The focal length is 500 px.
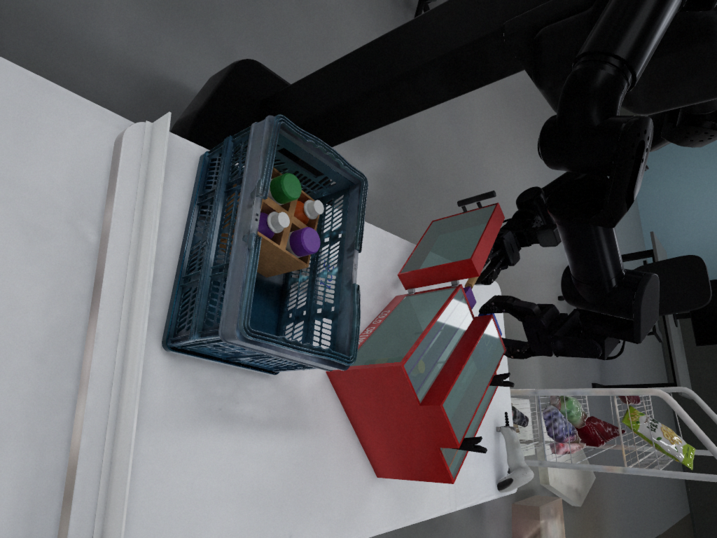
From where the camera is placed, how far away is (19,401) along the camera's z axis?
55.2cm

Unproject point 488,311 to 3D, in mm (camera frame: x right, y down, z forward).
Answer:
(263, 86, 1014)

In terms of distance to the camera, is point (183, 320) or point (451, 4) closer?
point (183, 320)

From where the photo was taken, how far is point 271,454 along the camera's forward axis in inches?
29.69

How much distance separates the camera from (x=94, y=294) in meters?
0.612

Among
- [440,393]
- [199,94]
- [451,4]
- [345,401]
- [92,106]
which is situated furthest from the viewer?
[199,94]

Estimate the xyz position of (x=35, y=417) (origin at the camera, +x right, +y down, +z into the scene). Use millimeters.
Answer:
(-362, 166, 561)

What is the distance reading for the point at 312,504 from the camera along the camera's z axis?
2.627 ft

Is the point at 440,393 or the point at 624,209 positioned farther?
the point at 440,393

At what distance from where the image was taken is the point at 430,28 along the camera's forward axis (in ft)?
3.806

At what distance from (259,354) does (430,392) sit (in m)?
0.311

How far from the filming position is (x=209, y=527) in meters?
0.654

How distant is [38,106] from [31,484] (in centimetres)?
44.6

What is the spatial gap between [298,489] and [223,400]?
0.202 m

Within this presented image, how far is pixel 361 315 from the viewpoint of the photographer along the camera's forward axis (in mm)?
990

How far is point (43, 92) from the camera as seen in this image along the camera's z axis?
24.88 inches

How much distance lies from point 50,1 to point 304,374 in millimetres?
1309
